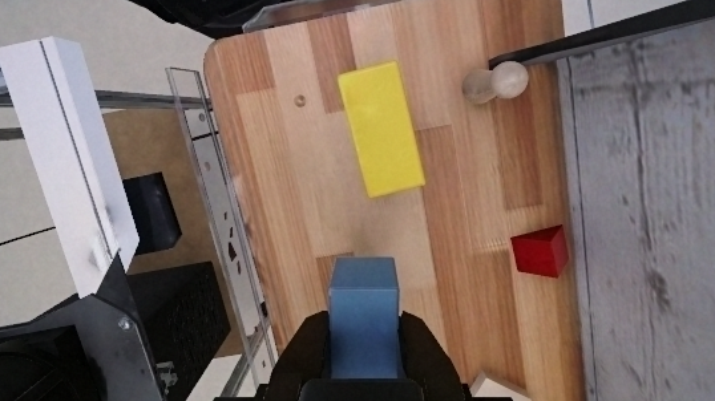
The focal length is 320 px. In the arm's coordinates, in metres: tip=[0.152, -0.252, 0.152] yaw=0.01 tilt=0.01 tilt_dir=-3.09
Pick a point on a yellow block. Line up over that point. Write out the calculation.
Yellow block: pixel (380, 106)
Where the gripper would land: (367, 242)
Offset right in the picture ≈ 0.007 m
Offset up in the picture ≈ 0.103 m
Picture right, in the arm's axes = (cos(yaw), sin(yaw)) = (cos(0.01), sin(0.01)) = (1.000, 0.010)
Picture up, in the arm's axes = (-sin(yaw), cos(yaw)) = (-0.010, 1.000)
Move = offset right × picture right + offset up × picture up = 0.007 × (1.000, 0.010) + 0.103 × (-0.010, 1.000) = (0.006, 0.103) m
Goal = tip + move = (0.152, -0.252) + (0.006, 0.103) = (0.158, -0.149) m
Distance to move = √(0.006² + 0.103²) = 0.103 m
Lined up before the move (within 0.02 m)? 0.103 ≥ 0.02, so no
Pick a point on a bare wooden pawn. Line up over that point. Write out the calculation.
Bare wooden pawn: pixel (509, 72)
Where the gripper would land: (367, 242)
Offset right in the picture ≈ 0.076 m
Offset up in the picture ≈ 0.120 m
Picture right, in the arm's axes = (cos(yaw), sin(yaw)) = (cos(0.01), sin(0.01)) = (1.000, 0.010)
Picture up, in the arm's axes = (-sin(yaw), cos(yaw)) = (-0.010, 1.000)
Move = offset right × picture right + offset up × picture up = 0.076 × (1.000, 0.010) + 0.120 × (-0.010, 1.000) = (0.075, 0.121) m
Goal = tip + move = (0.152, -0.252) + (0.075, 0.121) = (0.227, -0.131) m
Distance to move = √(0.075² + 0.121²) = 0.142 m
Lined up before the move (within 0.02 m)? 0.142 ≥ 0.02, so no
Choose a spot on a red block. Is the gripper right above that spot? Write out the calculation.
Red block: pixel (544, 252)
Where the gripper would land: (367, 242)
Offset right in the picture ≈ 0.127 m
Offset up in the picture ≈ -0.001 m
Picture right, in the arm's axes = (cos(yaw), sin(yaw)) = (cos(0.01), sin(0.01)) = (1.000, 0.010)
Picture up, in the arm's axes = (-sin(yaw), cos(yaw)) = (-0.010, 1.000)
Move = offset right × picture right + offset up × picture up = 0.127 × (1.000, 0.010) + (-0.001) × (-0.010, 1.000) = (0.127, 0.000) m
Goal = tip + move = (0.152, -0.252) + (0.127, 0.000) = (0.279, -0.252) m
Distance to move = √(0.127² + 0.000²) = 0.127 m
Lined up (within 0.02 m)? 0.127 ≥ 0.02, so no
